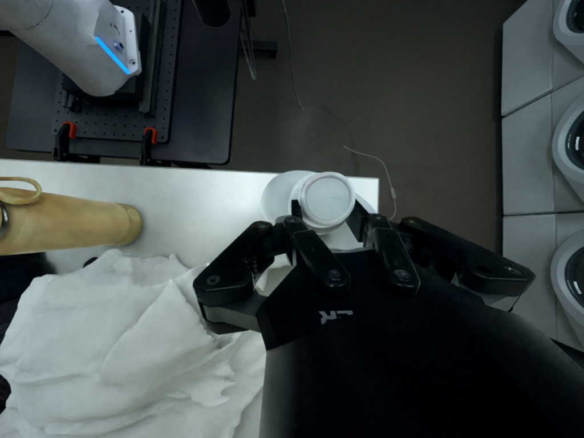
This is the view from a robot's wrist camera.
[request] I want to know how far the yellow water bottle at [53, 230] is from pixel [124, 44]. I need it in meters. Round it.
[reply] roughly 0.46 meters
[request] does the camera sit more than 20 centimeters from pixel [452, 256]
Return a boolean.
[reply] false
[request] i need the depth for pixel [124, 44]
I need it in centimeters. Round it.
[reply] roughly 45 centimeters
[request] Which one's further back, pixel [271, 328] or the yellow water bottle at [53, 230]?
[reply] the yellow water bottle at [53, 230]
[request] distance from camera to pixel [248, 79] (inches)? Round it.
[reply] roughly 56 inches
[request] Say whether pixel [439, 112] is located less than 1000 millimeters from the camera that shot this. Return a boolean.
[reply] false
